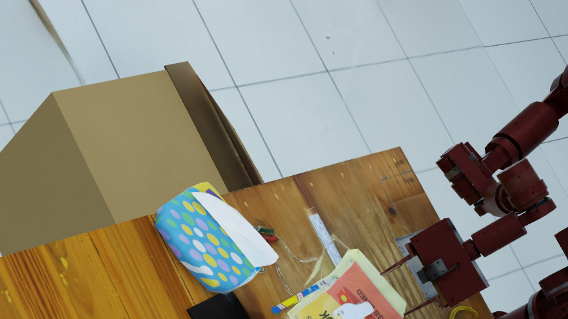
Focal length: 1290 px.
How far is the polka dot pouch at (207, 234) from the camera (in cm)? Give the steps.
Physical span ≈ 19.8 cm
Edges: (172, 198), (250, 279)
Span in pixels = sqrt((250 - 172)^2 + (279 - 198)^2) = 112 px
Depth = focal length * physical span / span in pixels = 1290 * 19.8 / 112 = 228.1 cm
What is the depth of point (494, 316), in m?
2.893
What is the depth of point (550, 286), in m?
2.705
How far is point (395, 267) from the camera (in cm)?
231.2
